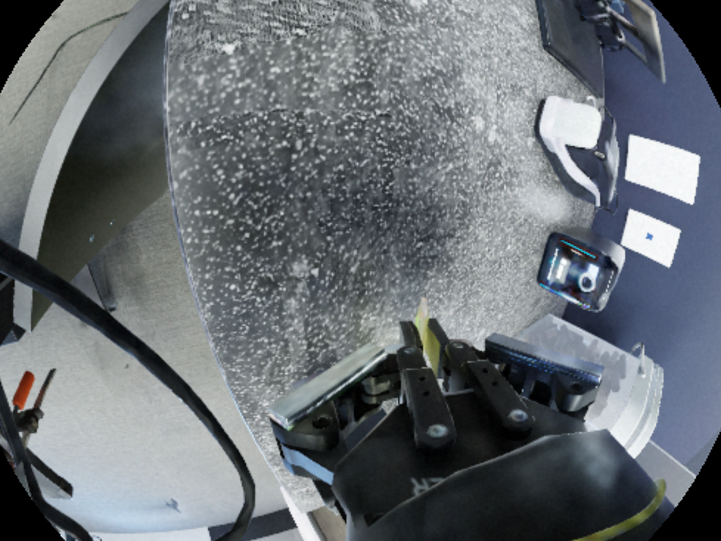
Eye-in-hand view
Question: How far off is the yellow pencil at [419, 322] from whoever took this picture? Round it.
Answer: approx. 15 cm

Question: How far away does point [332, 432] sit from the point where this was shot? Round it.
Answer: approx. 7 cm

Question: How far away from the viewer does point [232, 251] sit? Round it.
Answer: approx. 12 cm

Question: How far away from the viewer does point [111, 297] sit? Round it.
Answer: approx. 73 cm

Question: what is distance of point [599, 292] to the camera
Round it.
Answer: approx. 23 cm

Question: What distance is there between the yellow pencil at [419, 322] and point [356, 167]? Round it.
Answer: approx. 9 cm

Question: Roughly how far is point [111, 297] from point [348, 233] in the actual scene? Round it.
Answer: approx. 111 cm

